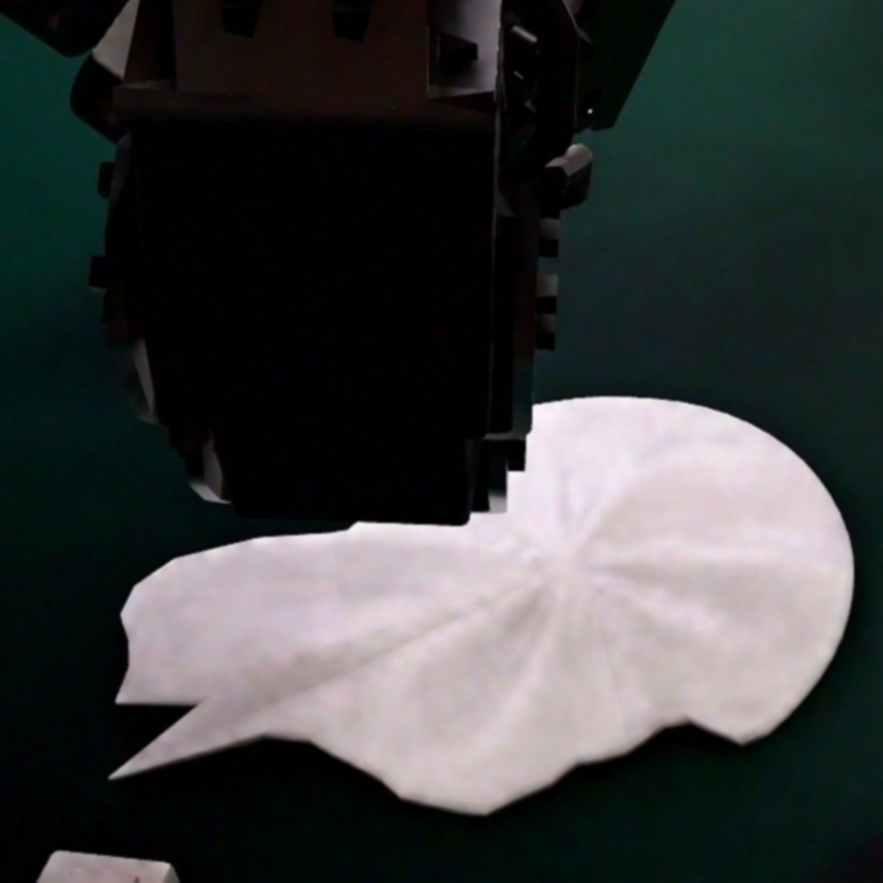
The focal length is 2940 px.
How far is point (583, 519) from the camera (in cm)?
41.9
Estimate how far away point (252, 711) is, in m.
0.411
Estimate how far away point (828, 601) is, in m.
0.401
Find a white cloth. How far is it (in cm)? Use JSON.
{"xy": [670, 584], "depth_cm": 40.8}
